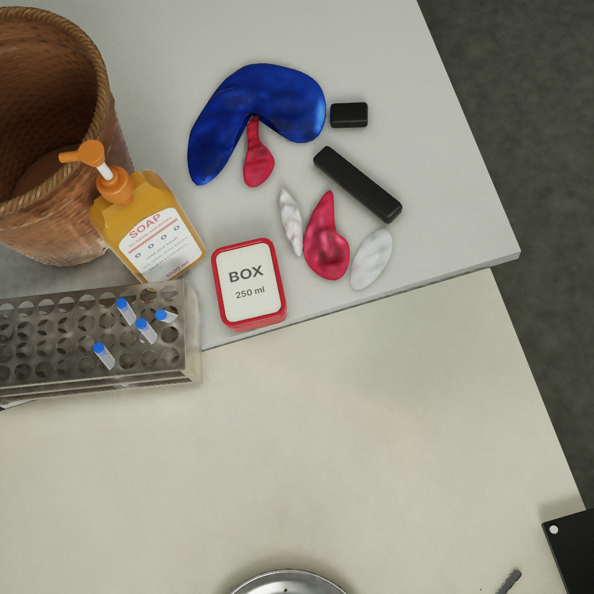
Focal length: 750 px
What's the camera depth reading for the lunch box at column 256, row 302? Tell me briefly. Approximately 37.1in.
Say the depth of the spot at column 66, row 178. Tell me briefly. 32.1in.
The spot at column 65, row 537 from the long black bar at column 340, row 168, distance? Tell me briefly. Looks like 22.9in.
